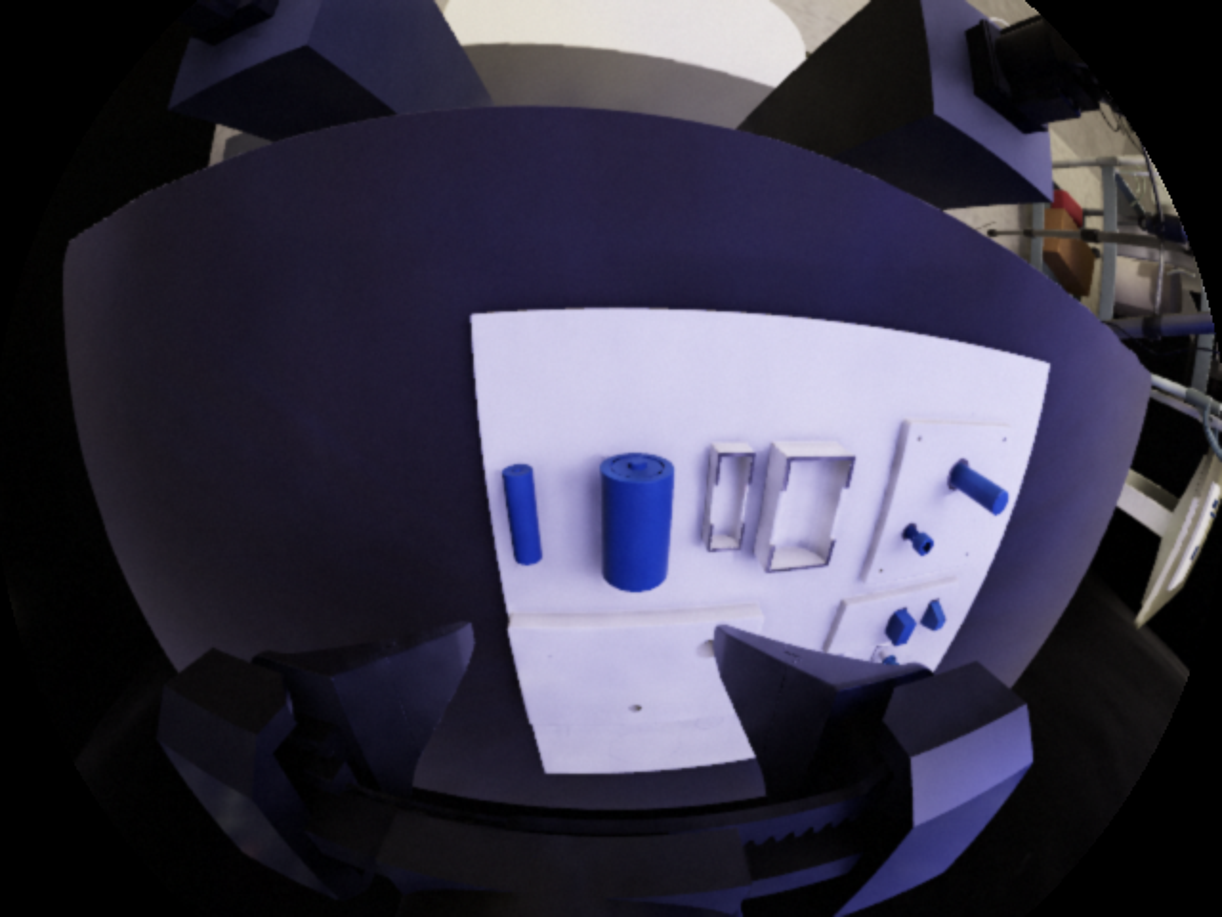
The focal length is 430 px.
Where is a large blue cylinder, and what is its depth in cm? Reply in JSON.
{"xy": [631, 541], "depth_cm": 18.1}
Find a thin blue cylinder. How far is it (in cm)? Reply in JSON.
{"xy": [522, 499], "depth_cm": 19.2}
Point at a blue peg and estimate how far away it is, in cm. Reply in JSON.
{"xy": [991, 501], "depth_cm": 16.9}
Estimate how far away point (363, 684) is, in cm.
7.6
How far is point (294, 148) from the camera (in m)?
0.135
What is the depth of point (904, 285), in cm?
17.7
